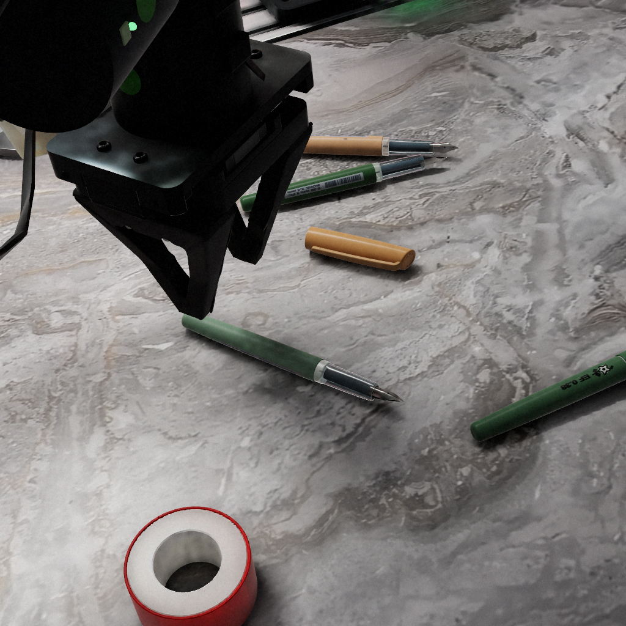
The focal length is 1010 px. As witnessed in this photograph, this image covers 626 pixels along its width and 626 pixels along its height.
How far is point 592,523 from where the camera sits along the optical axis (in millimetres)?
421

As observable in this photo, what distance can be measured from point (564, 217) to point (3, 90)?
0.346m

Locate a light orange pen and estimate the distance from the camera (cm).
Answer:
[410,147], 59.6 cm

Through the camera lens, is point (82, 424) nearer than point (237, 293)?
Yes

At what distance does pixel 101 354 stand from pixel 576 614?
25.7 cm

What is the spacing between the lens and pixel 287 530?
42.9 centimetres

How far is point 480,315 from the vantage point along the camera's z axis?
0.509 metres

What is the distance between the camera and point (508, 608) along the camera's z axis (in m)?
0.397

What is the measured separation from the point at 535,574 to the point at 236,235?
20.3 cm

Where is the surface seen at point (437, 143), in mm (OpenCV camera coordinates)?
(74, -100, 597)

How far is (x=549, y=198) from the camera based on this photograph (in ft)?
1.864

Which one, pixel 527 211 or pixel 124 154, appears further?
pixel 527 211

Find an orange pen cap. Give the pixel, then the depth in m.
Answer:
(331, 244), 0.538 m

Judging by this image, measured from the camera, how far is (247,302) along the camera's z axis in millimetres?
527

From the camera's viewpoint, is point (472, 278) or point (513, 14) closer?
point (472, 278)

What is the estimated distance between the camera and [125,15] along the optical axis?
28.5cm

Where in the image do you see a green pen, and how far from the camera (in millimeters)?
[506, 416], 450 millimeters

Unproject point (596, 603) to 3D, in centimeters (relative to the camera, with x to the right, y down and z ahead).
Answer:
(11.1, 11.4, 39.6)

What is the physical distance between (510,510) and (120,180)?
211 mm

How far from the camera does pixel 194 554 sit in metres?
0.416
